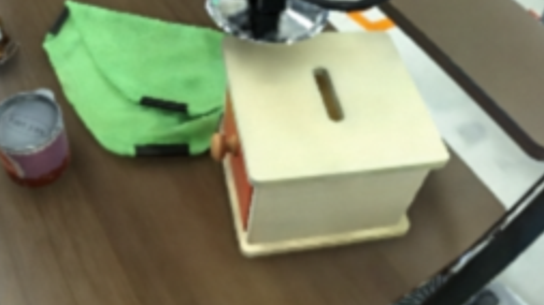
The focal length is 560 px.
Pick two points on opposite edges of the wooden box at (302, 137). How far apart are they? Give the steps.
True span: about 17.5 cm
Edges: (210, 150), (431, 120)
Span in pixels = sqrt((431 - 210)^2 + (150 - 120)^2) = 223 px
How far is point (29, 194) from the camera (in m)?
0.45
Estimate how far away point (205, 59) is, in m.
0.59
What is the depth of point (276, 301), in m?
0.43
